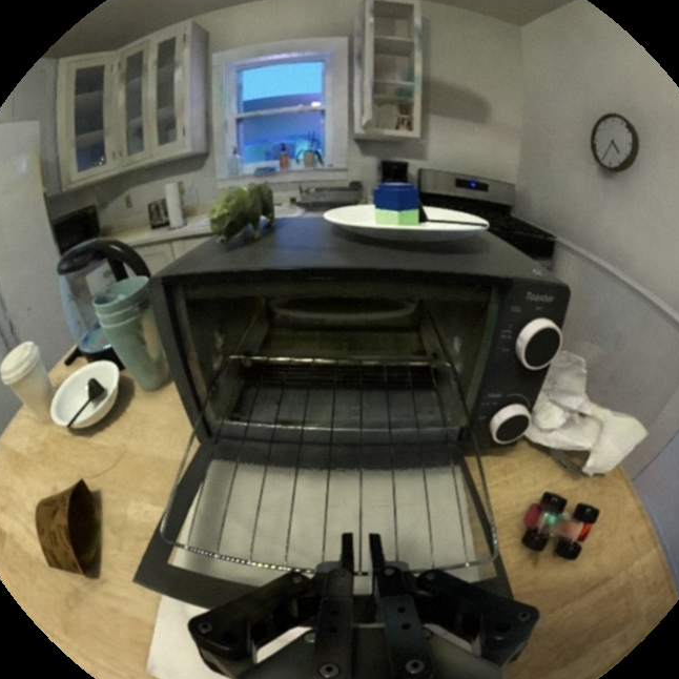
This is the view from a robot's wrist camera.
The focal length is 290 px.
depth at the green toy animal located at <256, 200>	26.4 centimeters.
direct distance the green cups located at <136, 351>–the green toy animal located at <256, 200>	25.4 centimeters.
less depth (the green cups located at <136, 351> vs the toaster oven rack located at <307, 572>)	The toaster oven rack.
